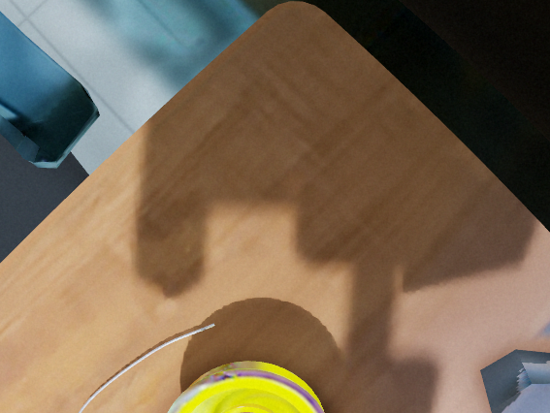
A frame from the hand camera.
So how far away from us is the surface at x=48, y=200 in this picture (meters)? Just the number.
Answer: 0.480
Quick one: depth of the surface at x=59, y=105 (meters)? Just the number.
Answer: 0.303
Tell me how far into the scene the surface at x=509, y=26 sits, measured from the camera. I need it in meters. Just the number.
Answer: 0.787
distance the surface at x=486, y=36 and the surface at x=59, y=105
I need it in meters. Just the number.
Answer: 0.755
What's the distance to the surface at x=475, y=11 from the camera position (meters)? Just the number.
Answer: 0.822
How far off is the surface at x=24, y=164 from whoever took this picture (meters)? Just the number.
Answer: 0.483
